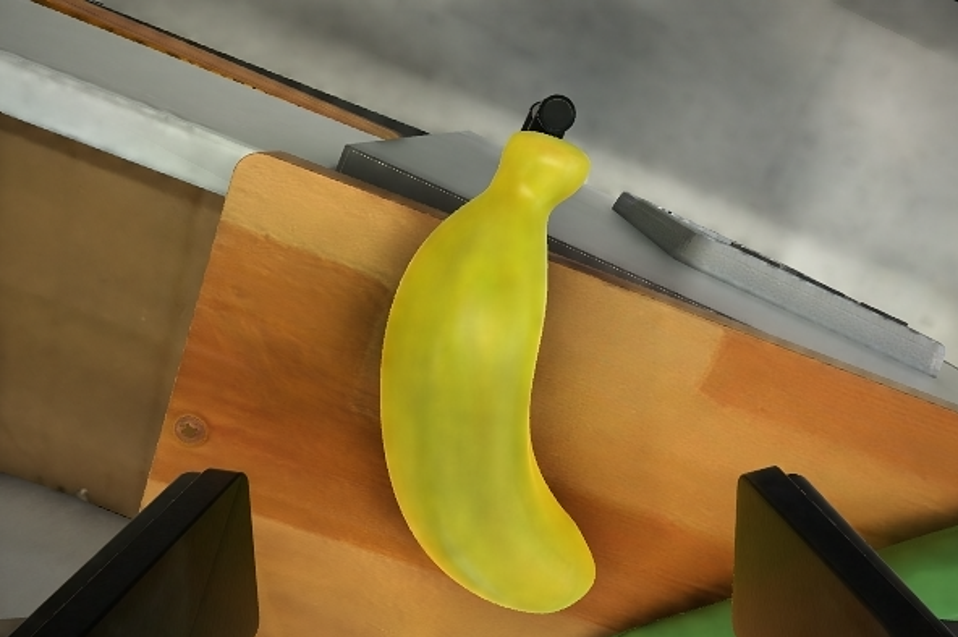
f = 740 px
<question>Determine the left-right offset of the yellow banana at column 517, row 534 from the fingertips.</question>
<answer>0.3 centimetres to the right</answer>
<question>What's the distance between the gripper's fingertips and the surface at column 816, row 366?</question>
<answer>9.3 centimetres</answer>
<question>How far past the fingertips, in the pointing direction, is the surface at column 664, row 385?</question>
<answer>6.5 centimetres</answer>
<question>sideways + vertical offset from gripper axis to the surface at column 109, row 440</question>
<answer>14.4 centimetres to the left and 5.1 centimetres down</answer>
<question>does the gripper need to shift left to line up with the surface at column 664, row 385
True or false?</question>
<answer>False</answer>
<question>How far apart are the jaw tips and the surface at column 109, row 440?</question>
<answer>22.4 centimetres</answer>
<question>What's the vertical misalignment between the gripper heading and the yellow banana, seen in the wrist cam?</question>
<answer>2.1 centimetres down</answer>
